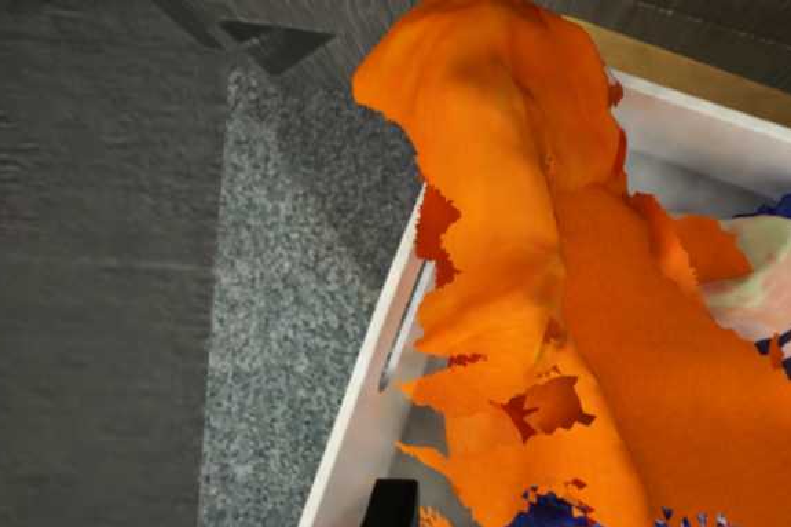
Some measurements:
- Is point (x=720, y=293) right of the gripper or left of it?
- Hmm, right.
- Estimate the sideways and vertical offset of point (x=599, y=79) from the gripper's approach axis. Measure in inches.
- The sideways and vertical offset from the gripper's axis to point (x=599, y=79) is 0.7 inches to the right and 2.8 inches up.
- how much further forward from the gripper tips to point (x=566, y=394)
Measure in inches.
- Around 7.3 inches to go.
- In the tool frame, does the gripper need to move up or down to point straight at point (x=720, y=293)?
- In the gripper's frame, the vertical direction toward point (x=720, y=293) is down.
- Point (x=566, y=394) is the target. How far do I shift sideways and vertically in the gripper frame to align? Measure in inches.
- It's 0.1 inches to the left and 2.0 inches down in the gripper's frame.
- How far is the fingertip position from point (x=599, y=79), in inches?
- 11.1 inches in a straight line.
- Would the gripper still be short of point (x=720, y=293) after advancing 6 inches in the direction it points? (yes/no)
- Yes.
